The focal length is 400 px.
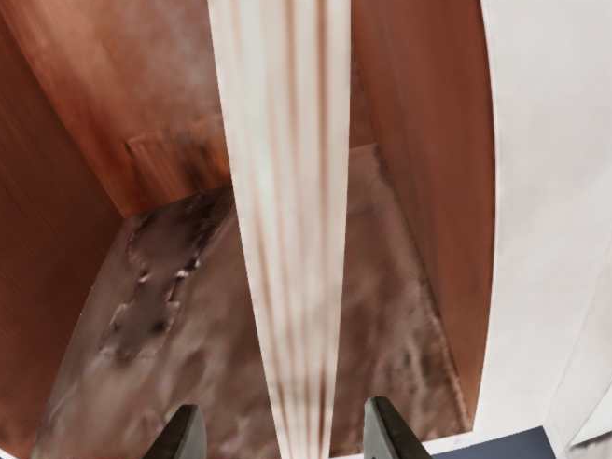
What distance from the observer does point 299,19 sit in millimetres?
43

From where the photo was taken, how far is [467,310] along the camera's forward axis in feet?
0.444

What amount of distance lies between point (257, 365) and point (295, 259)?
0.173 metres

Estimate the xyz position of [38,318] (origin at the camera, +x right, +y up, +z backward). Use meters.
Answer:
(-0.209, -0.064, -0.261)

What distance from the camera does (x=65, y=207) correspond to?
328 mm

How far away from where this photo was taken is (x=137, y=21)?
29.7 cm

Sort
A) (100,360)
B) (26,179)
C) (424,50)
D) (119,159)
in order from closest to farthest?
(424,50) → (100,360) → (26,179) → (119,159)

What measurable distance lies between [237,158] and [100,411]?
0.246m

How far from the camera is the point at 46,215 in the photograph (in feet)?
0.981

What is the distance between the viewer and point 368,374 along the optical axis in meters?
0.197

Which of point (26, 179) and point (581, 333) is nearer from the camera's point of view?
point (581, 333)

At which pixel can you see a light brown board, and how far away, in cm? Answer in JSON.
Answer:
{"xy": [284, 168], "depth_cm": 5.6}

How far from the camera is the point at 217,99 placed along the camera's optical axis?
0.348 m

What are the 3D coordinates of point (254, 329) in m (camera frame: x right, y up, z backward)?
(-0.032, -0.062, -0.243)

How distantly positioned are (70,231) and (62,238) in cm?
1.4

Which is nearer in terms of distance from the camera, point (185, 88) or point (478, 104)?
point (478, 104)

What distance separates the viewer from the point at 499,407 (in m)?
0.142

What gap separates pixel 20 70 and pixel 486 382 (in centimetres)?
42.1
